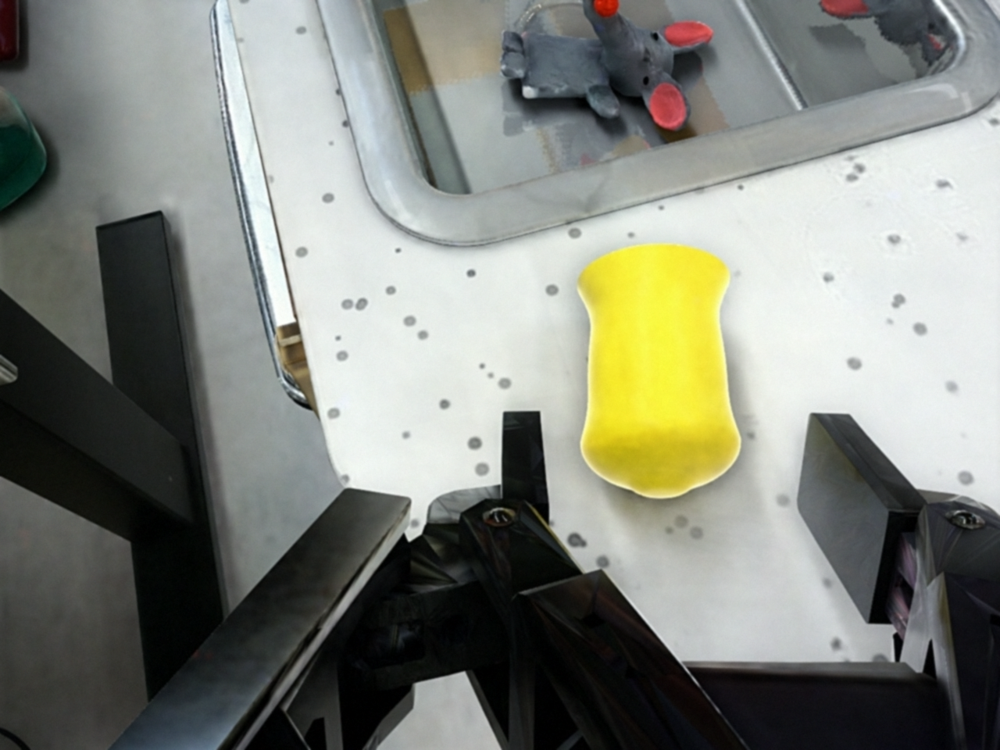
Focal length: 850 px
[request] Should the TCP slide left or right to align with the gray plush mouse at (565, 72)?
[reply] left
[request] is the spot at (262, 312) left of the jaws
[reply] yes
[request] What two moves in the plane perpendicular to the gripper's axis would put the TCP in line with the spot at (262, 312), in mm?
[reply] left: 138 mm / down: 34 mm
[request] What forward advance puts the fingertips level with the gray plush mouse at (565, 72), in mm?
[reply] 181 mm
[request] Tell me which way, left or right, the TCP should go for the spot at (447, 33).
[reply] left
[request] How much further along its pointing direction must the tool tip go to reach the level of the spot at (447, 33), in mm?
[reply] 213 mm
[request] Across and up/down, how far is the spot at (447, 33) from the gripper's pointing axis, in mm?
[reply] left: 57 mm / up: 78 mm
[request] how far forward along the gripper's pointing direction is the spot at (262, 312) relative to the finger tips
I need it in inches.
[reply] 7.8 in
